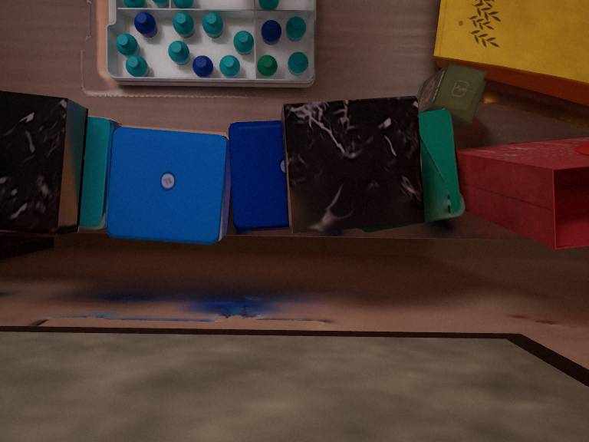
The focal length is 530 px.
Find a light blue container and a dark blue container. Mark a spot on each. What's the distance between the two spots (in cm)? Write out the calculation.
Light blue container: at (189, 207), depth: about 57.1 cm
Dark blue container: at (251, 153), depth: about 57.3 cm
Offset across the image: about 8.8 cm
Depth offset = 57.3 - 57.1 = 0.2 cm
Total distance = sqrt(offset across the image^2 + depth offset^2) = sqrt(8.8^2 + 0.2^2) = 8.8 cm
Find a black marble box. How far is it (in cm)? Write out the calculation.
Pixel: (374, 166)
Edges: (284, 168), (420, 160)
Apparent size = sqrt((420 - 284)^2 + (168 - 160)^2) = 136 px
Real size: about 13.5 cm
Depth = focal length * real size / apparent size = 530 * 13.5 / 136 = 52.6 cm
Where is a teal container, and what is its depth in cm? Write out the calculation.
Pixel: (100, 161)
Edges: (96, 229), (105, 117)
Apparent size = sqrt((105 - 96)^2 + (229 - 117)^2) = 112 px
Real size: about 11.9 cm
Depth = focal length * real size / apparent size = 530 * 11.9 / 112 = 56.3 cm
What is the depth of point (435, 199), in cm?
58.8
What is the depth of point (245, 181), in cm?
57.4
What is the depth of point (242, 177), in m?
0.57
